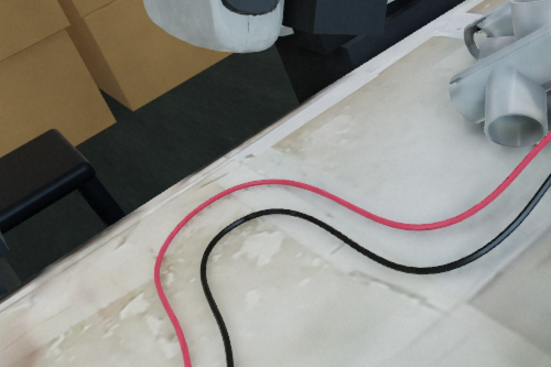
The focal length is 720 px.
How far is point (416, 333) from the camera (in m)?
0.312
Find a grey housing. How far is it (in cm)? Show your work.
Position in the image: (536, 65)
Endpoints: (504, 48), (547, 128)
Span in the image = √((547 - 504)² + (128 - 48)²) = 91 px
True span ≈ 5.2 cm
Distance from the camera = focal length · true span / span in the image = 720 · 5.2 / 91 = 41.1 cm
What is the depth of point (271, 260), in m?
0.391
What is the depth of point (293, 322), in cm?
34.4
